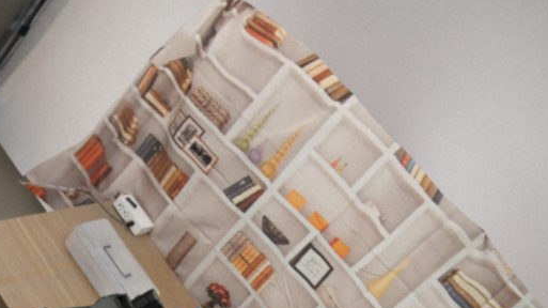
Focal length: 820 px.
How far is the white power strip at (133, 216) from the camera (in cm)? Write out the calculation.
True size ≈ 15.1 cm
Edge pixels: (119, 196), (145, 233)
Size in the image = √((145 − 119)² + (233 − 196)²) = 45 px
Distance = focal length × true size ÷ size in the image = 820 × 15.1 ÷ 45 = 275.2 cm
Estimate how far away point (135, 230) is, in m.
2.719
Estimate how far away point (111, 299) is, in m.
1.739
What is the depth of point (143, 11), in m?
3.500
